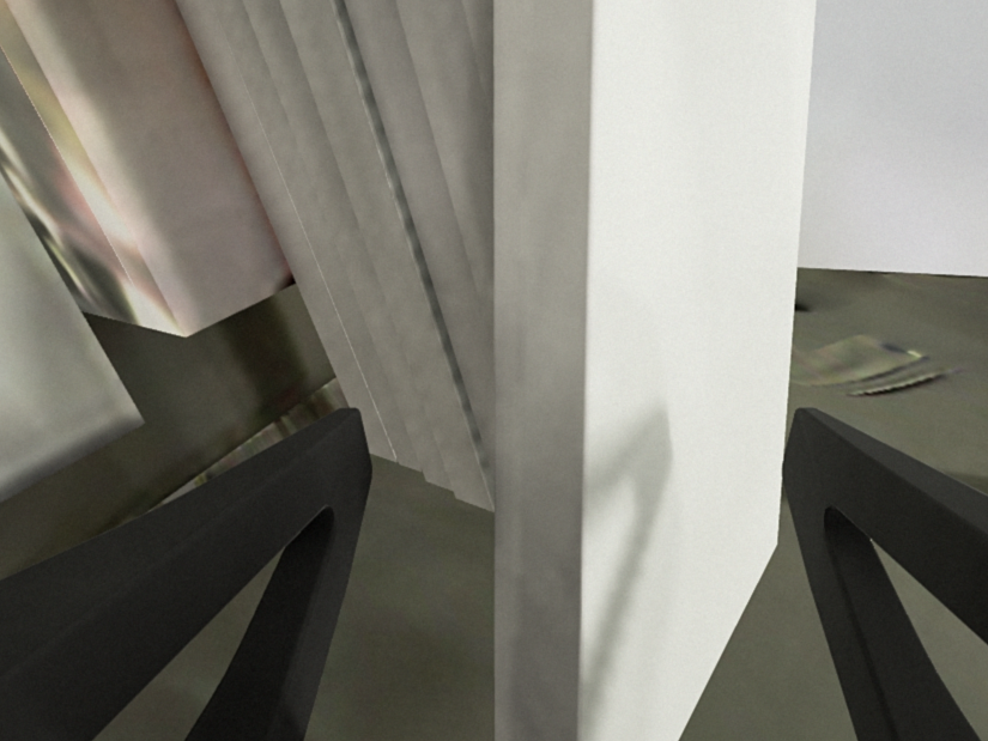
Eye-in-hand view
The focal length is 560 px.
Question: To point the jaws dead-on at the spot at pixel (91, 47), how much should they move horizontally and vertically in the gripper frame, in inches? Roughly is fine. Write numbers in words.
Answer: four inches to the left, two inches up

Question: Between the spot at pixel (67, 11) and the spot at pixel (446, 521), which lies closer to the gripper fingers?
Answer: the spot at pixel (67, 11)

Question: How far in front of the end effector tip, along its axis, is the spot at pixel (91, 47), in inches? Roughly is fine. Write numbers in words.
Answer: three inches

